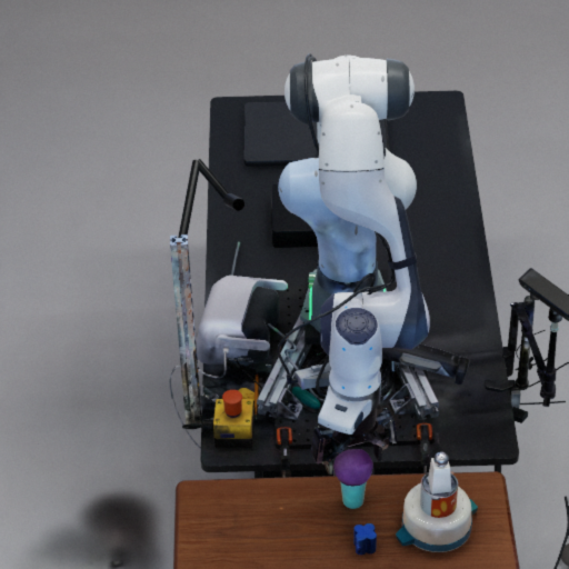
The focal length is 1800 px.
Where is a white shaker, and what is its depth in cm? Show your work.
Position in the image: (440, 472)
Opposite edges: (429, 474), (450, 471)
Size in pixels = √((450 − 429)² + (474 − 471)²) = 21 px
Physical size ≈ 3.8 cm
Depth = focal length × physical size ÷ size in pixels = 1800 × 3.8 ÷ 21 = 325.7 cm
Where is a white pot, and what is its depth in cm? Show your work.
Position in the image: (425, 530)
Opposite edges: (403, 510), (472, 525)
Size in pixels = √((472 − 403)² + (525 − 510)²) = 71 px
Physical size ≈ 12.5 cm
Depth = focal length × physical size ÷ size in pixels = 1800 × 12.5 ÷ 71 = 316.9 cm
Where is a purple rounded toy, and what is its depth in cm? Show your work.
Position in the image: (348, 467)
Opposite edges: (353, 448), (353, 486)
Size in pixels = 486 − 448 = 38 px
Physical size ≈ 6.6 cm
Depth = focal length × physical size ÷ size in pixels = 1800 × 6.6 ÷ 38 = 312.6 cm
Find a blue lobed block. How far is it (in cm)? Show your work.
Position in the image: (363, 538)
Opposite edges: (365, 524), (365, 553)
Size in pixels = 553 − 524 = 29 px
Physical size ≈ 5.0 cm
Depth = focal length × physical size ÷ size in pixels = 1800 × 5.0 ÷ 29 = 310.3 cm
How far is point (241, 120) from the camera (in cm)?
421.7
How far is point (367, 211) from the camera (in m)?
2.991
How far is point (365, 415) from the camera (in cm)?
302.5
